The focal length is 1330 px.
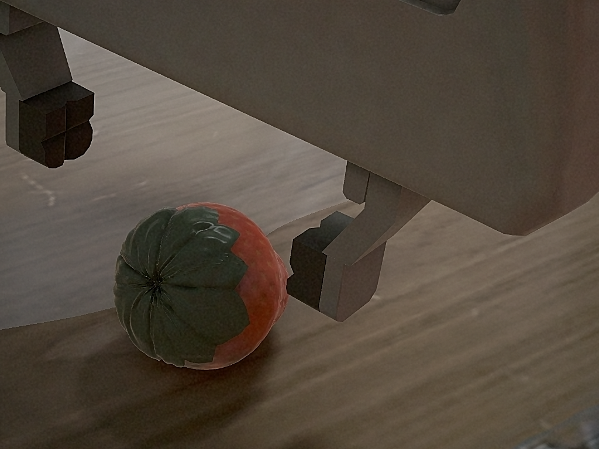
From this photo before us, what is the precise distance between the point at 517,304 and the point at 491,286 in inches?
0.41

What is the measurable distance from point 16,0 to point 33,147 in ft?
0.15

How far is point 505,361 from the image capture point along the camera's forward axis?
35.7 cm

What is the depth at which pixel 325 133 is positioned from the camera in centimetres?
27.1

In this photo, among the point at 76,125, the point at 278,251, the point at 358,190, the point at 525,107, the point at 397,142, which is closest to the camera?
the point at 525,107

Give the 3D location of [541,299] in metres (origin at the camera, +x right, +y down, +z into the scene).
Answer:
(0.070, 0.021, 0.383)

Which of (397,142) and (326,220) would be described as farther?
(326,220)

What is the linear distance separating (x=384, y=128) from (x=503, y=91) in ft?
0.09

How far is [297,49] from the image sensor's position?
0.27 meters

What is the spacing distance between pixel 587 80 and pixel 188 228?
0.396 ft

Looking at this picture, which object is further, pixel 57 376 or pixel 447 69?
pixel 57 376

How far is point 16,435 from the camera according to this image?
317 mm

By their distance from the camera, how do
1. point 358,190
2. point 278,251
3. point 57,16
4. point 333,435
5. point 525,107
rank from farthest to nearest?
point 278,251, point 333,435, point 57,16, point 358,190, point 525,107

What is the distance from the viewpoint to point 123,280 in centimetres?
33.0

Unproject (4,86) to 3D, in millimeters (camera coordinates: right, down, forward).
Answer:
(-75, -35, 339)

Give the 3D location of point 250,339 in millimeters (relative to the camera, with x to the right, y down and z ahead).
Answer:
(-12, 28, 327)

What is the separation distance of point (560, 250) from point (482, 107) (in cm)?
16.9

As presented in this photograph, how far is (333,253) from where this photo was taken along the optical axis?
294mm

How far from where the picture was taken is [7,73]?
336 millimetres

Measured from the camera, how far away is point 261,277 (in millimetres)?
325

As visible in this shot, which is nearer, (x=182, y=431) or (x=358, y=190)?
(x=358, y=190)

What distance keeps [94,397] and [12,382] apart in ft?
0.07

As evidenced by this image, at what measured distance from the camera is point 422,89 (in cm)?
25.2
